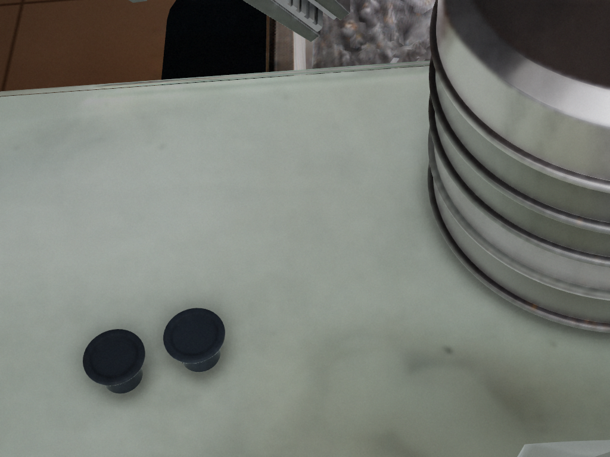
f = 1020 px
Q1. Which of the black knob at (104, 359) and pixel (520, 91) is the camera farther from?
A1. Looks like the black knob at (104, 359).

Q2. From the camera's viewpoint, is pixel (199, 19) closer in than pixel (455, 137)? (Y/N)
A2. N

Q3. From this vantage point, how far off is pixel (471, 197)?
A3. It's 15.5 inches away.

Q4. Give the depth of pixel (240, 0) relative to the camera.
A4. Roughly 53.0 inches.

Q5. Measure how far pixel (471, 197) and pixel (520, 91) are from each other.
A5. 2.7 inches or so.

